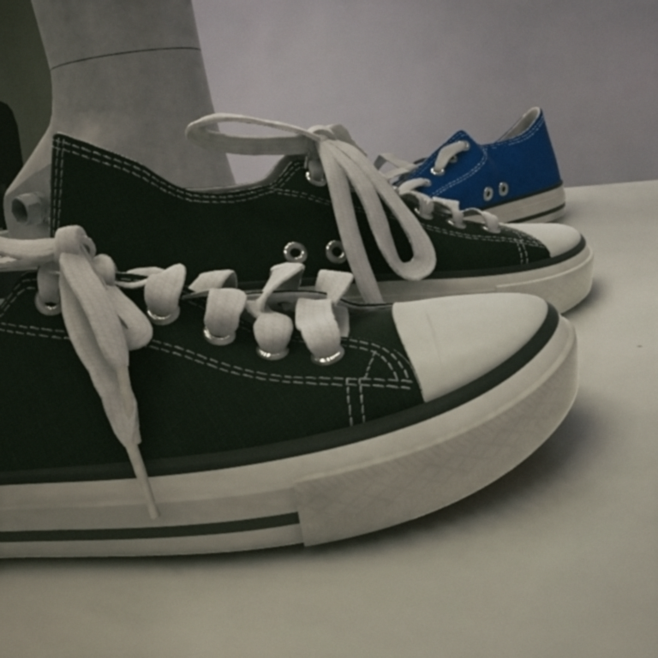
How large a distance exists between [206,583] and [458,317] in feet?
0.321

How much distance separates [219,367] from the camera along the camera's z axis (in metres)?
0.179

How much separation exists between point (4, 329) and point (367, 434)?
0.353 feet

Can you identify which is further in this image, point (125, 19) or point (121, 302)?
point (125, 19)

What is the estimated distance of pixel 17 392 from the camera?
0.596ft

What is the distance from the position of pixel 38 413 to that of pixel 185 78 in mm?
354

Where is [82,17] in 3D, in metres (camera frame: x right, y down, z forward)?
(-0.161, -0.204, 0.436)

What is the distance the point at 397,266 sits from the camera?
0.253 meters

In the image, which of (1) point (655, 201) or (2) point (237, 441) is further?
(1) point (655, 201)

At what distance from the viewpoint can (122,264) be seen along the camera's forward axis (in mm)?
228

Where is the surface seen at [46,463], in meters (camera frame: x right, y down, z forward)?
(-0.074, 0.035, 0.174)

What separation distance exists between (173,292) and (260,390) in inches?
1.49

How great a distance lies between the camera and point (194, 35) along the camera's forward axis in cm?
48.1

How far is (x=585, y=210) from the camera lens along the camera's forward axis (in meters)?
0.514

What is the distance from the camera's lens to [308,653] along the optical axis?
0.136m

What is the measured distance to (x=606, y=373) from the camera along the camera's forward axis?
9.35 inches

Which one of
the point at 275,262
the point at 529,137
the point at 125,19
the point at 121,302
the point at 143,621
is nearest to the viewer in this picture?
the point at 143,621
